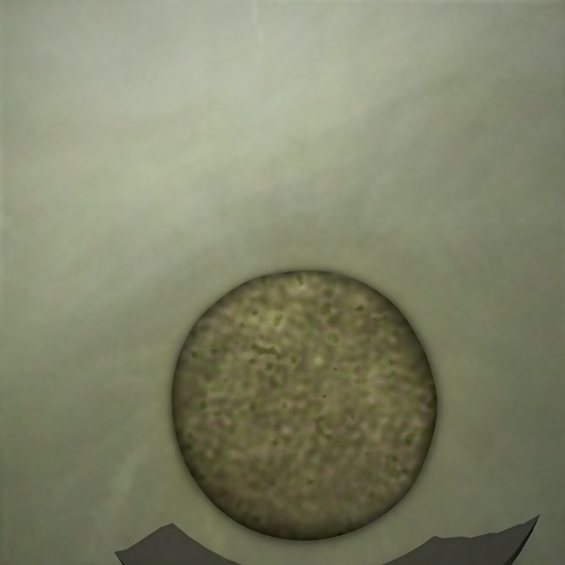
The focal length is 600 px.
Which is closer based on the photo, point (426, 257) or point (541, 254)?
point (541, 254)

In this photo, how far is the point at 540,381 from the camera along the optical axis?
9.1cm

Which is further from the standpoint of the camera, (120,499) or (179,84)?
(120,499)

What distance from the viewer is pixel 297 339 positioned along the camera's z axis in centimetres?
14.0

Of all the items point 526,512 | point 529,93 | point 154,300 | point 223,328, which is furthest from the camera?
point 223,328

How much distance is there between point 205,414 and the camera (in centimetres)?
13.8

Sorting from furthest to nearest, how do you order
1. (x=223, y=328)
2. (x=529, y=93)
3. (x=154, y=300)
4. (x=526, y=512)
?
(x=223, y=328) → (x=154, y=300) → (x=526, y=512) → (x=529, y=93)

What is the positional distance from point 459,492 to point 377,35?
0.277ft

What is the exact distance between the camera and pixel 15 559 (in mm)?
67

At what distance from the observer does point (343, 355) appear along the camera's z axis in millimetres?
139

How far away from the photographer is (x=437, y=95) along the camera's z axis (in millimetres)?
68

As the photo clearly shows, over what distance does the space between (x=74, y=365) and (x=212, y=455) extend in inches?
2.27

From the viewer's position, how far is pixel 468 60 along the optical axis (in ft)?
0.202

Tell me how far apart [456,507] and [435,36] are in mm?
83

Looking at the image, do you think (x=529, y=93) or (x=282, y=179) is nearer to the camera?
(x=529, y=93)

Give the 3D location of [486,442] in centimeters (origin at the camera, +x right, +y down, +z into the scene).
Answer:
(3.7, 2.9, 10.8)

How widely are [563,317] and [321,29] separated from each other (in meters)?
0.050

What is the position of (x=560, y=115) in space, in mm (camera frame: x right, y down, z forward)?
(28, -17, 61)

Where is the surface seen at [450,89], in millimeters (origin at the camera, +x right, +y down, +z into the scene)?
(19, -21, 66)

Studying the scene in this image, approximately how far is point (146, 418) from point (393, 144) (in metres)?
0.074

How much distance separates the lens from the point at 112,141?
0.221 ft

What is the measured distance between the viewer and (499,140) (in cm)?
7.0

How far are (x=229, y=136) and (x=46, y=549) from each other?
0.056 meters
